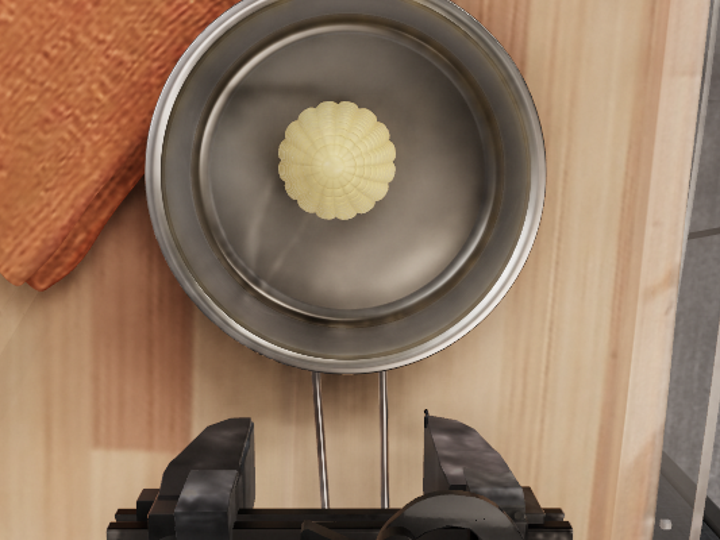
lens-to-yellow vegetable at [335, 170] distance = 17.6 cm.
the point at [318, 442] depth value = 20.5 cm.
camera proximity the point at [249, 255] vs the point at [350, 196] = The point at [350, 196].
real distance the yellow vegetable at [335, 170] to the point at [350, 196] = 1.0 cm.
